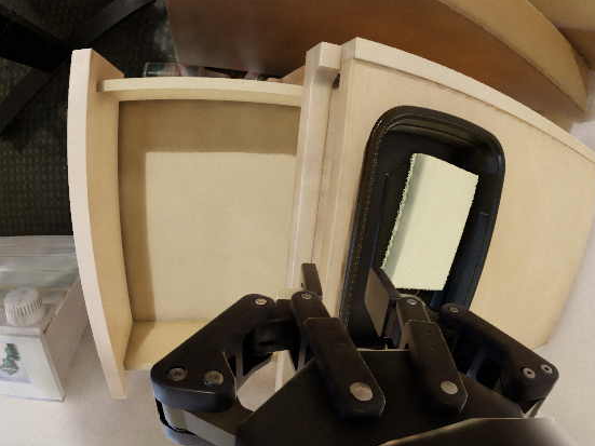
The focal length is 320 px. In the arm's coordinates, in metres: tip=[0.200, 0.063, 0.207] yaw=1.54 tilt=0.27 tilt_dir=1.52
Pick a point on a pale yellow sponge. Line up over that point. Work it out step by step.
Pale yellow sponge: at (435, 211)
Where the gripper would land: (254, 190)
Error right in the picture ≈ 0.114 m
Error up in the picture ≈ 0.029 m (measured parallel to the ground, though from here the point appears below the landing spot)
Picture right, in the arm's axes = (cos(yaw), sin(yaw)) = (cos(1.54), sin(1.54)) = (0.031, 1.000)
Picture up, in the arm's axes = (-sin(yaw), cos(yaw)) = (-1.000, 0.031)
Move = error right * picture right + error up * picture up = 0.114 * (0.031, 1.000) + 0.029 * (-1.000, 0.031) = (-0.025, 0.115) m
New position = tip + move = (0.200, 0.063) + (-0.025, 0.115) = (0.175, 0.178) m
Distance to move = sqrt((-0.025)^2 + 0.115^2) = 0.118 m
Lined up already (within 0.02 m)? 0.118 >= 0.02, so no
